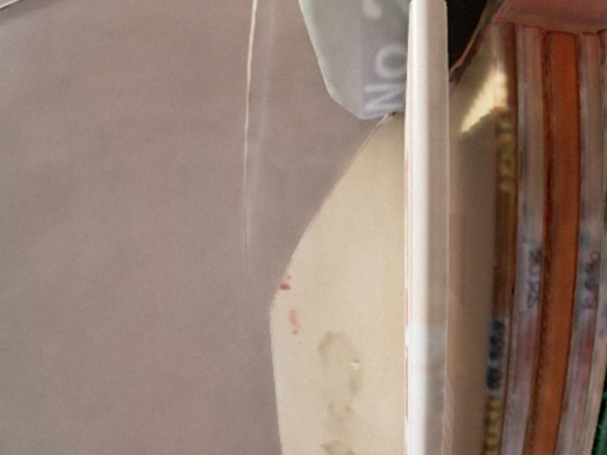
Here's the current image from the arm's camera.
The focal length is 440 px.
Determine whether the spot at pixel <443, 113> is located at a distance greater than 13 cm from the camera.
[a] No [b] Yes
a
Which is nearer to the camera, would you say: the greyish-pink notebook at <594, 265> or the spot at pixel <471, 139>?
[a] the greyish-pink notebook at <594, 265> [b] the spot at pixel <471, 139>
a
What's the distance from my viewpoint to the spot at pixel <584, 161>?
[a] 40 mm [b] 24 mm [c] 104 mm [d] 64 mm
c
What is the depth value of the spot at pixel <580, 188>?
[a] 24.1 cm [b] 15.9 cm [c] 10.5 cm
c
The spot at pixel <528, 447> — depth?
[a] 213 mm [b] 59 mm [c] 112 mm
c
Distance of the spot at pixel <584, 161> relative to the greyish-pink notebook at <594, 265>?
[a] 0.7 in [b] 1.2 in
b
